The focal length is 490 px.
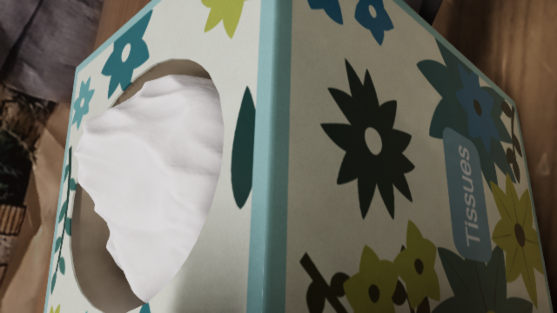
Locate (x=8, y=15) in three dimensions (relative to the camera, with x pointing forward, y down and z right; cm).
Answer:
(49.9, -14.4, -27.6)

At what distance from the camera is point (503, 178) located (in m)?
0.16

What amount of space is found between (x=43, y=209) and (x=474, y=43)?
476 mm

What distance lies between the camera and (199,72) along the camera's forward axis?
0.13 meters

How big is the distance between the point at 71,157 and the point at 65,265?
1.44 inches

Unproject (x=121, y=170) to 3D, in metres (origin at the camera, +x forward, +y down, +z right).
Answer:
(0.111, 0.003, -0.036)

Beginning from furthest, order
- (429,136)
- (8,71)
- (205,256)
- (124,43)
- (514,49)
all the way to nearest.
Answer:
1. (8,71)
2. (514,49)
3. (124,43)
4. (429,136)
5. (205,256)

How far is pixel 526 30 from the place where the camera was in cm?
19.4

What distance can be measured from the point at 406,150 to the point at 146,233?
2.57 inches

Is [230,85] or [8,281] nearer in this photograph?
[230,85]

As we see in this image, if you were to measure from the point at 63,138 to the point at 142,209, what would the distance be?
466mm

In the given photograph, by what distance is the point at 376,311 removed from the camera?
98 mm

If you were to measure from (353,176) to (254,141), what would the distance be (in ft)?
0.08

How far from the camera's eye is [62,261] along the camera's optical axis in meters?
0.15

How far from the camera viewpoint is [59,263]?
0.503 ft

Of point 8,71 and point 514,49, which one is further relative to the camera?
point 8,71

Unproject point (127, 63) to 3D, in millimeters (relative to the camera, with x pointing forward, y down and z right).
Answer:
(146, -28, -45)

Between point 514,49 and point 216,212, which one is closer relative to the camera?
point 216,212

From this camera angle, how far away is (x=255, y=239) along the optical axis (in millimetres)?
84

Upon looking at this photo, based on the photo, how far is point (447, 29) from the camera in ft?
0.72

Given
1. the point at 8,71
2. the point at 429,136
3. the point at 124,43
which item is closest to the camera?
the point at 429,136

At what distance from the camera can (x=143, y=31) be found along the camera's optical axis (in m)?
0.14

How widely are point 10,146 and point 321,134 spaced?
47.5 centimetres
